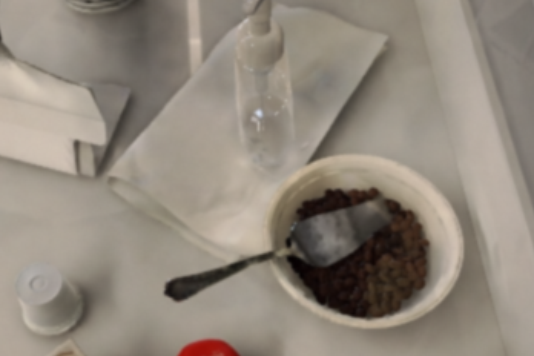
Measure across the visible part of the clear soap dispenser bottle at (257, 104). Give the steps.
Real size: about 4.9 cm
Edge pixels: (236, 106), (292, 103)
Apparent size = sqrt((292 - 236)^2 + (106 - 103)^2) = 56 px
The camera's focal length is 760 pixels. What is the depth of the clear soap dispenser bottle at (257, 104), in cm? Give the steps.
Distance from the camera = focal length * real size / apparent size = 760 * 4.9 / 56 = 66.5 cm
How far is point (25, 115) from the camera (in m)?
0.683
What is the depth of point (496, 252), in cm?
61.1
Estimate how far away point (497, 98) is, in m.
0.603
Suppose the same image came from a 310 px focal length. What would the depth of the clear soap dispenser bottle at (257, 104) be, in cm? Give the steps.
Distance from the camera = focal length * real size / apparent size = 310 * 4.9 / 56 = 27.1 cm
